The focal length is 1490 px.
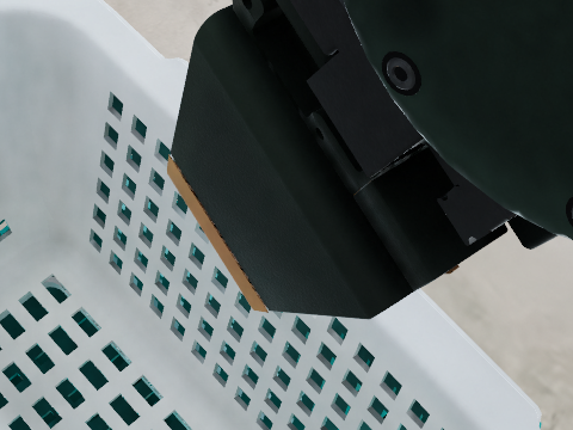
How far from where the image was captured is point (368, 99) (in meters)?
0.235

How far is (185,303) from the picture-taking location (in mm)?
481

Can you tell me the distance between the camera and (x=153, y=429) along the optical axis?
474 millimetres

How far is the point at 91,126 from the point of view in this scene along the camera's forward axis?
0.446 metres

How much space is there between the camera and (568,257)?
0.539 m

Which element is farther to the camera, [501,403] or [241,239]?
[501,403]

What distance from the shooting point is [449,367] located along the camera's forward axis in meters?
0.379

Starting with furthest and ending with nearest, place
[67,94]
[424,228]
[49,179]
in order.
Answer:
1. [49,179]
2. [67,94]
3. [424,228]

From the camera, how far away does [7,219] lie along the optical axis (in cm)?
48.6

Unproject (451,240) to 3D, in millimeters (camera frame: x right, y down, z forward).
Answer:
(28, 4, 257)

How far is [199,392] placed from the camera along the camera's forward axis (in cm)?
47.7

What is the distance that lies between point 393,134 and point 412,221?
26mm

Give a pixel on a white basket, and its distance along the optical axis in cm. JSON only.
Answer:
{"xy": [25, 71], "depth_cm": 44.2}

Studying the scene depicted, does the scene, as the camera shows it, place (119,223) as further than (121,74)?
Yes

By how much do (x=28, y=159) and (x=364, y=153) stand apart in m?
0.248

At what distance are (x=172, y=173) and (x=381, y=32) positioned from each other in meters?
0.142

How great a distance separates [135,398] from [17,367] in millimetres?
51

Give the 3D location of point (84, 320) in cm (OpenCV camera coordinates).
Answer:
(-7.0, 3.6, 51.4)
